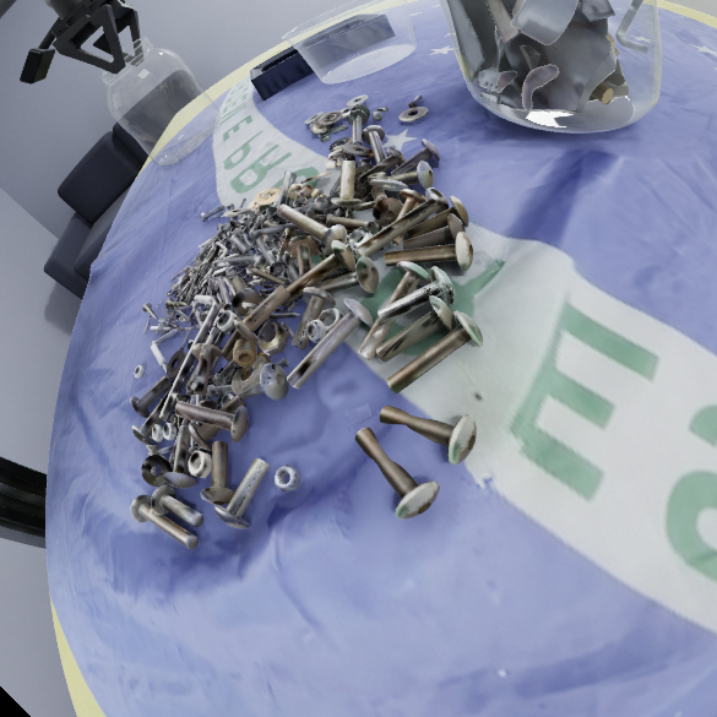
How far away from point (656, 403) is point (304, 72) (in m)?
0.431

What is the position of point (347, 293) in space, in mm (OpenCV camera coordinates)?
(-4, -23, 124)

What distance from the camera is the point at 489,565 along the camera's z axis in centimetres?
6.9

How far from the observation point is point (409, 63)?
21.7 cm

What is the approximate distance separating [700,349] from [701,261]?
0.033 m

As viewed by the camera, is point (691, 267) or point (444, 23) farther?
point (444, 23)

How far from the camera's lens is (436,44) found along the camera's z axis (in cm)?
22.4

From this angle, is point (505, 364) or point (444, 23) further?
point (444, 23)

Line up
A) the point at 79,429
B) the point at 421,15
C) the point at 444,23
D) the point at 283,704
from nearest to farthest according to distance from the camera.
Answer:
the point at 283,704 → the point at 79,429 → the point at 444,23 → the point at 421,15

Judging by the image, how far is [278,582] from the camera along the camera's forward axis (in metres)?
0.082

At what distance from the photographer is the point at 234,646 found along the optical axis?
82 mm

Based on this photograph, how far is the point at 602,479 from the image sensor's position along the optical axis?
6.6 centimetres

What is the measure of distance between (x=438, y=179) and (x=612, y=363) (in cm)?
10.1

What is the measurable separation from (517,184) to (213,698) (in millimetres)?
219

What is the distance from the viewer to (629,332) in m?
0.076

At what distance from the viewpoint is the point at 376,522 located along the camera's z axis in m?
0.080

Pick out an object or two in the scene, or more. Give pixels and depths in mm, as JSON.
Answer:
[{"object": "large clear jar", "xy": [568, 38], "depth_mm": 68}, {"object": "fastener", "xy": [466, 435], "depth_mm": 75}, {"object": "clear container", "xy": [363, 38], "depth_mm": 196}, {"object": "clear glass jar", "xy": [151, 94], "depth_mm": 256}]

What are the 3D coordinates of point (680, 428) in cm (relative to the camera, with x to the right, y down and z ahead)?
(7.9, 1.9, 6.0)
